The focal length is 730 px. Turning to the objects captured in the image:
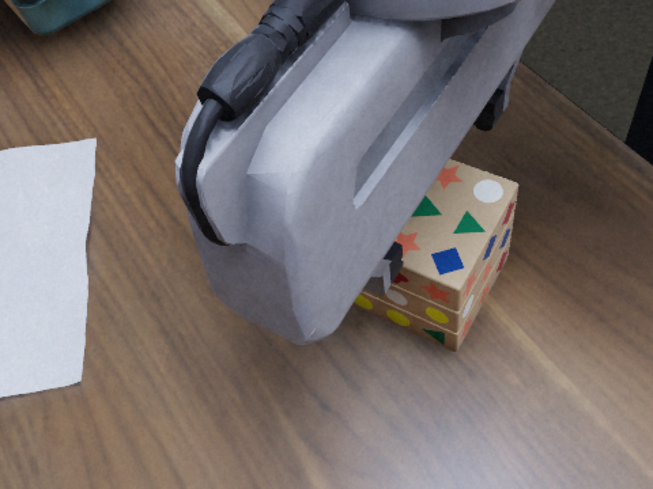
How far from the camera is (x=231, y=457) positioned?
30.2 cm

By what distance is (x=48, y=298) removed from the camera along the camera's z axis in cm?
35.7

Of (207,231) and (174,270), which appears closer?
(207,231)

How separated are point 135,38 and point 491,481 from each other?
1.114 feet

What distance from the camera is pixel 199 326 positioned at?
339 mm

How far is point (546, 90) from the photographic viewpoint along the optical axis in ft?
1.287

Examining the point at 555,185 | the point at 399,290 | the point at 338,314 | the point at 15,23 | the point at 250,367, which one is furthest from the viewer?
the point at 15,23

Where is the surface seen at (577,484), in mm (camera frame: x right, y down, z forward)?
(97, 92, 279)

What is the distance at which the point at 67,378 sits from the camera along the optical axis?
1.086 ft

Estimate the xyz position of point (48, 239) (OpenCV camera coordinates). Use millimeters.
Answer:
(-143, -2, 375)

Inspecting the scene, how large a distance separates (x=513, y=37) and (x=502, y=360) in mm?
139

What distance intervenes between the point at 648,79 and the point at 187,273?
1.664 feet

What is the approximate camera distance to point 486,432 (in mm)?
294

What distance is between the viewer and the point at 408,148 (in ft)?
0.651

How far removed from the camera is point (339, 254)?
0.610 ft

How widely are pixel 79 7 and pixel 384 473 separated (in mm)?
353

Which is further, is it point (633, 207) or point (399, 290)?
point (633, 207)

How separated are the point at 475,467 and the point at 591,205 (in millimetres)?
141

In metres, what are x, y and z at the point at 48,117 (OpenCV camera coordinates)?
(-0.164, -0.075, 0.430)

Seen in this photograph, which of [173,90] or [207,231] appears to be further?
[173,90]

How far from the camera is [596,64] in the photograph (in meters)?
1.575

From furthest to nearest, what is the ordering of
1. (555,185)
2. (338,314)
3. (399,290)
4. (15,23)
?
(15,23) > (555,185) > (399,290) > (338,314)

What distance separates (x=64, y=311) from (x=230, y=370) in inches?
3.58
